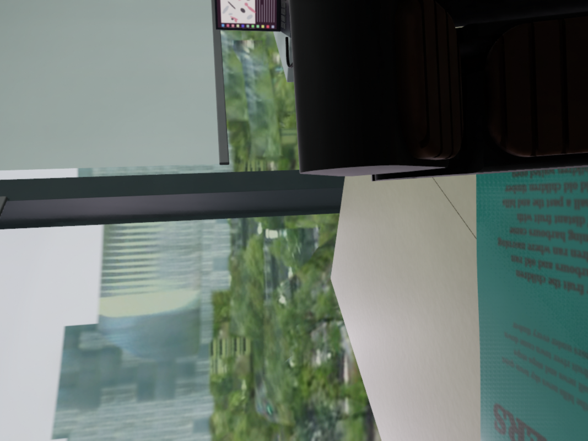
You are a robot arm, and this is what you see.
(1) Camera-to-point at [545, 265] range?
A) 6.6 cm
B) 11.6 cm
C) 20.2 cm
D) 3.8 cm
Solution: C)
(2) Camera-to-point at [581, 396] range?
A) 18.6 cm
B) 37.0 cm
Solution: A)
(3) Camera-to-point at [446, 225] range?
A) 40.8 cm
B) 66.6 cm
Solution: A)
